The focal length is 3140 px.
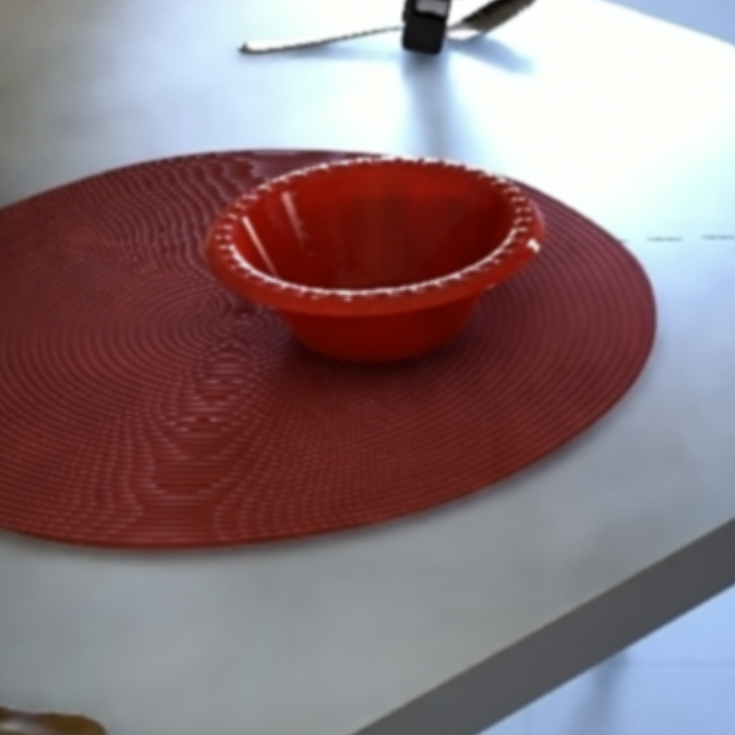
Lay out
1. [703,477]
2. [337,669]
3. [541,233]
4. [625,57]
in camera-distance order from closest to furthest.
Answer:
1. [337,669]
2. [703,477]
3. [541,233]
4. [625,57]

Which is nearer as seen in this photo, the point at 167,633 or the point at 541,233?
the point at 167,633

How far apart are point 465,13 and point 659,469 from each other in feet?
1.662

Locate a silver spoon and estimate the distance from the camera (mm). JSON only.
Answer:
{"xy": [491, 21], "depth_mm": 1703}

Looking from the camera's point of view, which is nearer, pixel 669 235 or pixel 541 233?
pixel 541 233

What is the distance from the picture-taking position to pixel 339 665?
3.872 ft

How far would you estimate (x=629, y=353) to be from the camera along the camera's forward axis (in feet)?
4.500

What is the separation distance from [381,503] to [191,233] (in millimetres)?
278

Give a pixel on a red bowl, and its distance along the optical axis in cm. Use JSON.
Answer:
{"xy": [347, 221], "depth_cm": 144.4}

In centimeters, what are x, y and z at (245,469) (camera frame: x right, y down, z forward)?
(-5.1, 4.2, 130.7)

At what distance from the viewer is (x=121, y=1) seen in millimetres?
1785

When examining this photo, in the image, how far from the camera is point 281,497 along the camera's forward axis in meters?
1.285

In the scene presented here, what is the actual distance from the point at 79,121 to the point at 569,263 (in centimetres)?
32.0

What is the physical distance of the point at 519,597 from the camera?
3.977 feet

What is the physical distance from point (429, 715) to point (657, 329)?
0.291m

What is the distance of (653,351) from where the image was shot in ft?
4.516

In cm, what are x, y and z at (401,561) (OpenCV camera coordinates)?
(1.3, 7.7, 124.1)

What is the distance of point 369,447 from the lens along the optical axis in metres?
1.317

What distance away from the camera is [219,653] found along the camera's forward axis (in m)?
1.193
